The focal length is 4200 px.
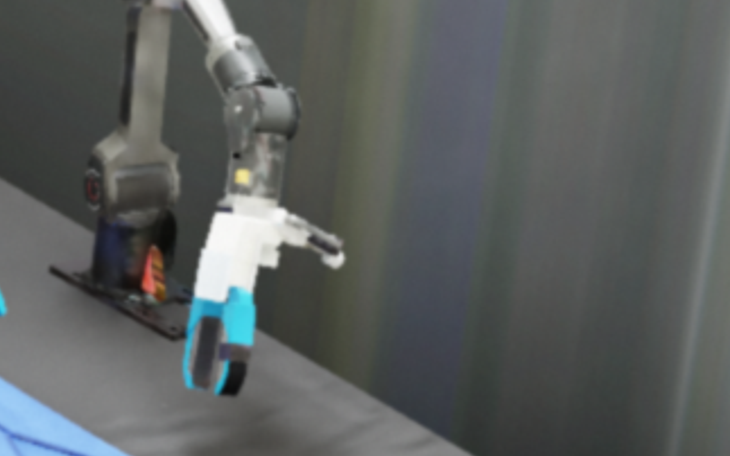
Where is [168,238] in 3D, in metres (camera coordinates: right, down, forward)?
(-0.227, 0.012, 4.859)

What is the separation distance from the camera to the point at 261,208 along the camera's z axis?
14.725ft

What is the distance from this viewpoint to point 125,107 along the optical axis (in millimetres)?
4763

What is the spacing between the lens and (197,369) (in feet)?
14.80

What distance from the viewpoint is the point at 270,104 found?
447.4cm

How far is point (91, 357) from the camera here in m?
4.72

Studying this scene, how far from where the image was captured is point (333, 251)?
452.3 centimetres

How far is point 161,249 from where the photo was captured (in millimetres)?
4859

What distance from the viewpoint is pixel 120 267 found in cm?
482.5

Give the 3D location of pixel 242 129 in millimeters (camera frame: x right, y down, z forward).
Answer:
(-130, -105, 4475)

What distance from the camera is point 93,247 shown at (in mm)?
4849

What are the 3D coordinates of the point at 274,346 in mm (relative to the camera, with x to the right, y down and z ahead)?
(-103, 136, 4805)
